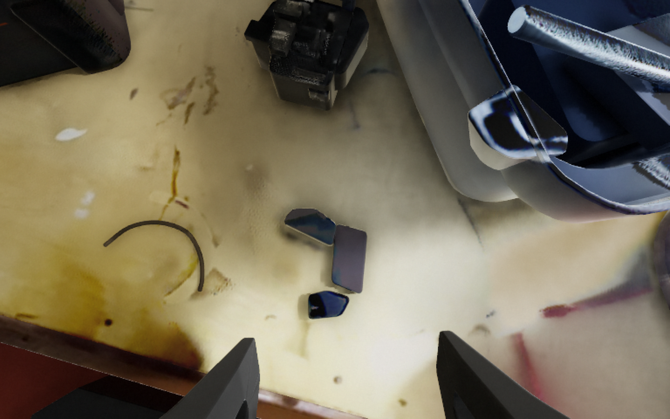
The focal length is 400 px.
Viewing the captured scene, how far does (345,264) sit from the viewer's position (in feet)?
0.738

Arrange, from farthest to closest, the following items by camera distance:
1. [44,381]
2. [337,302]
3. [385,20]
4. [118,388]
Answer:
1. [44,381]
2. [118,388]
3. [385,20]
4. [337,302]

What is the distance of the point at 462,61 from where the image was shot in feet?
0.419

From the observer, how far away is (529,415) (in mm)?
64

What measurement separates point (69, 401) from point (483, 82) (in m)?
0.843

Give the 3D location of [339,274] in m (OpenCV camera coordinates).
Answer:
(0.003, 0.036, 0.224)

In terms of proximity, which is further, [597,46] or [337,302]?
[337,302]

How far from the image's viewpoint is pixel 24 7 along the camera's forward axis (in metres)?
0.196

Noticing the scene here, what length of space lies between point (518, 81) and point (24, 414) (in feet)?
3.922

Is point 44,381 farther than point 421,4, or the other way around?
point 44,381

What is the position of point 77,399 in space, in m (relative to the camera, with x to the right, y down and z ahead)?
(-0.444, 0.327, 0.689)

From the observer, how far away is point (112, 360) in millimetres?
230

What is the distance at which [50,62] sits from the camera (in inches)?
9.45

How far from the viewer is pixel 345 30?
0.222 m

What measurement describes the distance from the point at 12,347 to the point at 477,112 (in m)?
1.203

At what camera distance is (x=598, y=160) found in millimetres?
240

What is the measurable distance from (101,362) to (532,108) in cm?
25.2
